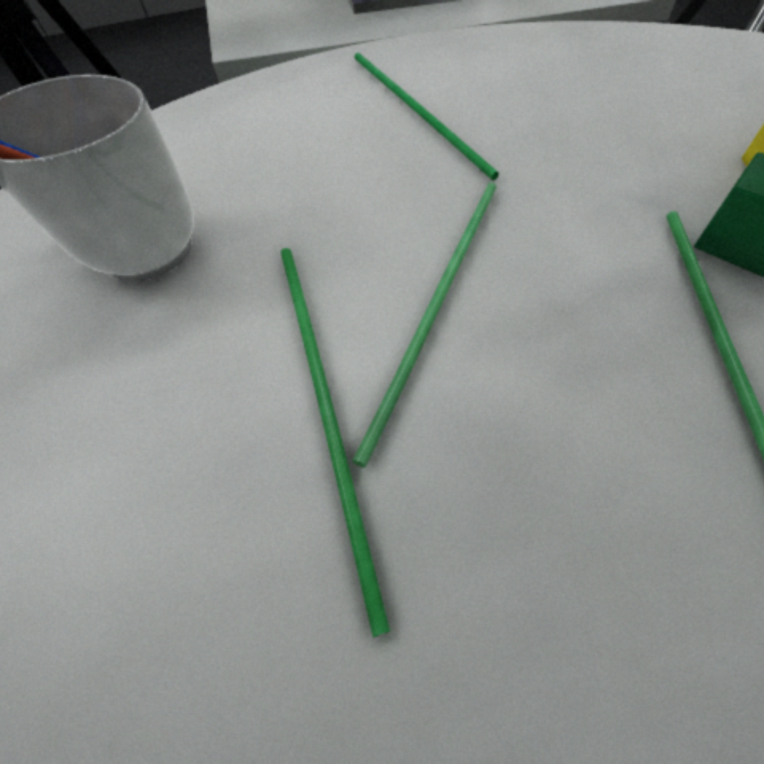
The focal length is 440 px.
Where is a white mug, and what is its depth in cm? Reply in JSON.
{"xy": [97, 175], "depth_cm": 23.0}
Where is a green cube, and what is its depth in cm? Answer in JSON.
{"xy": [761, 225], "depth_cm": 27.8}
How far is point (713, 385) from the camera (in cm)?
25.5
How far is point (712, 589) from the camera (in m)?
0.198
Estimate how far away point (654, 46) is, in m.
0.485
